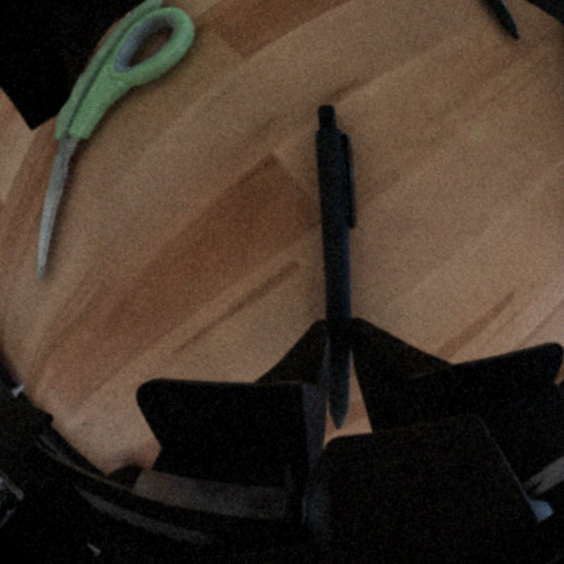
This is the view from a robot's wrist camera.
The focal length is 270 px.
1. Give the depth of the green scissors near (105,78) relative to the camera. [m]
It's roughly 0.088 meters from the lens.
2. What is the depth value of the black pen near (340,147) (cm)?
I'd estimate 7.9 centimeters.
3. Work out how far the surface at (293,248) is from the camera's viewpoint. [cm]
I'd say 12.0 centimeters.
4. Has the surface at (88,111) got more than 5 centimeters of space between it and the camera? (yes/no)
yes
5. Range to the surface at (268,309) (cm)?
About 13.1 centimeters.
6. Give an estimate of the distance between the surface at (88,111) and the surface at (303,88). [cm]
It comes to 11.0 centimeters.
